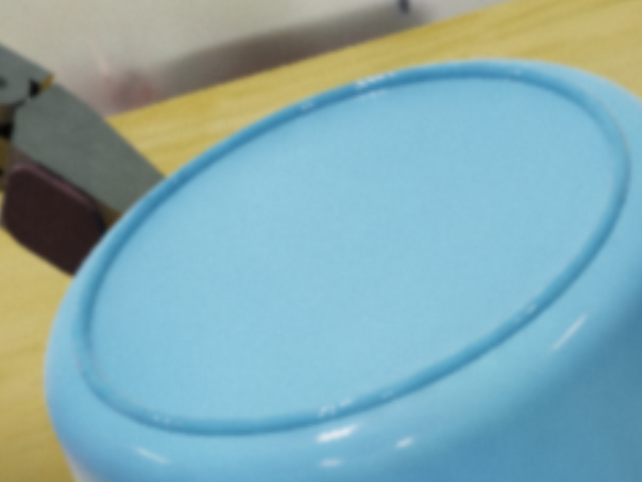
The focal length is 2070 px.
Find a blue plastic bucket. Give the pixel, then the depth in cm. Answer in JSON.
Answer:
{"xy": [371, 477], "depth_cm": 40.0}

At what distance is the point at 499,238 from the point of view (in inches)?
17.35

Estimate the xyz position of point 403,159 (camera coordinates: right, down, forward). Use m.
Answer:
(0.019, -0.019, 0.482)

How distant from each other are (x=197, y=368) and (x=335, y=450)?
2.03 inches

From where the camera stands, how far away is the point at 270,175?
19.60 inches

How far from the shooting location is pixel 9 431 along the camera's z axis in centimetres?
77.1

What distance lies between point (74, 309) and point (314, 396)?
0.079 m

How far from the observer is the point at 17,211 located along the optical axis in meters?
0.573

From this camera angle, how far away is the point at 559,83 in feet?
1.561

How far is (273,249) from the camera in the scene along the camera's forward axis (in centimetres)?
47.1

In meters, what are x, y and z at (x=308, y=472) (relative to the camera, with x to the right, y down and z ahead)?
(-0.002, 0.045, 0.402)

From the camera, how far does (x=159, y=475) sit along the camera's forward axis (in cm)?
41.9

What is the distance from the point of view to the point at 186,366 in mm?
444
